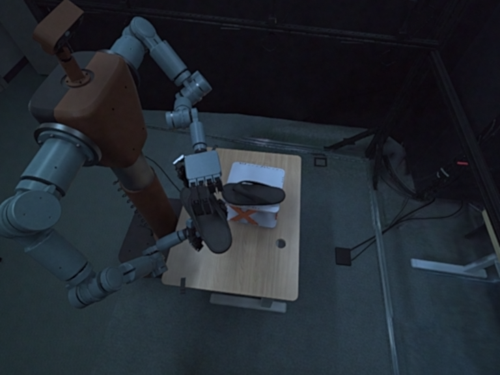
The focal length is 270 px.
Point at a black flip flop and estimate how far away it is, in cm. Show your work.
Position in the image: (256, 195)
Opposite edges: (253, 180), (253, 205)
Size in pixels = 205 - 180 = 25 px
Real size ≈ 11.4 cm
Depth = focal length * real size / size in pixels = 270 * 11.4 / 25 = 123.1 cm
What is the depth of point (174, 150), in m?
2.382
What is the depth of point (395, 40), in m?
1.462
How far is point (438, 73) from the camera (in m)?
1.376
